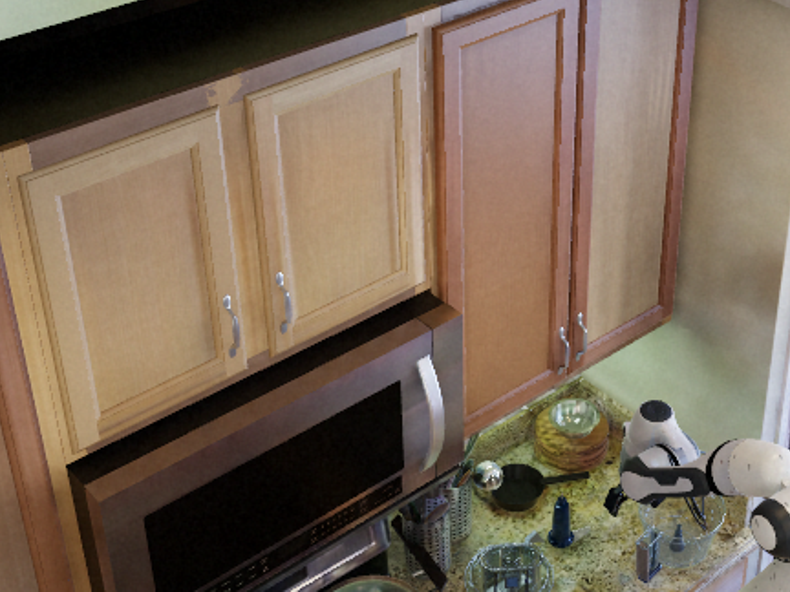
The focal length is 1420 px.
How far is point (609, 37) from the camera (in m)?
2.873
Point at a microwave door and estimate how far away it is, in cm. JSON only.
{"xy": [213, 483], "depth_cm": 243.5}
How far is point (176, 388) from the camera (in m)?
2.420
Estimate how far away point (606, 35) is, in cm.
286.3
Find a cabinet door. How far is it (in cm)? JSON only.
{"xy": [637, 84], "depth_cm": 299.9}
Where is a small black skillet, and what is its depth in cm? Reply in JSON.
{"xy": [520, 496], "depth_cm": 360.2}
